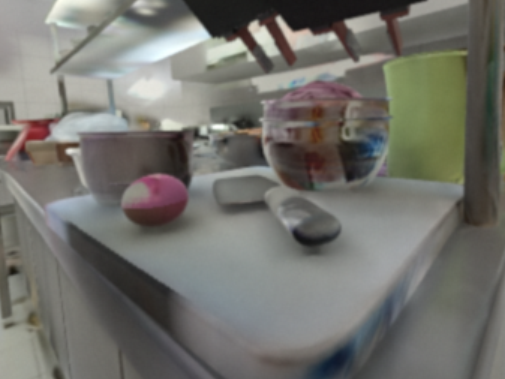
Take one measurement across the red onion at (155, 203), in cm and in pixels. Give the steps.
True size ≈ 4.3 cm
Opposite edges: (148, 175), (161, 226)
Size in the image = √((161 - 148)² + (226 - 175)²) = 53 px
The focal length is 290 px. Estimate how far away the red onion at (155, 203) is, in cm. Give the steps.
Depth = focal length × true size / size in the image = 290 × 4.3 / 53 = 23.5 cm
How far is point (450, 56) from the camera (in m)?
0.400
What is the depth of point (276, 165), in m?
0.361
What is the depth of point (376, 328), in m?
0.132
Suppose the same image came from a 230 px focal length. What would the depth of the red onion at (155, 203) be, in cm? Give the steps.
Depth = focal length × true size / size in the image = 230 × 4.3 / 53 = 18.7 cm
